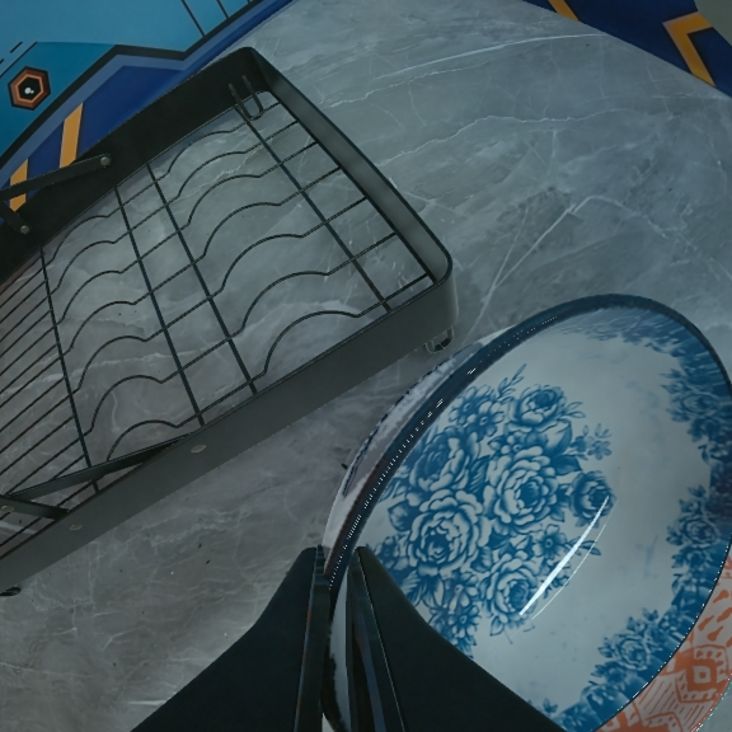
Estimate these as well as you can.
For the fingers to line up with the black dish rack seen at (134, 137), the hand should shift 16.2 centimetres to the left.
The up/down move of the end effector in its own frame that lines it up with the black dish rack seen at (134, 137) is 13.3 centimetres up.
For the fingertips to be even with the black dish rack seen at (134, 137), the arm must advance 33.5 centimetres.
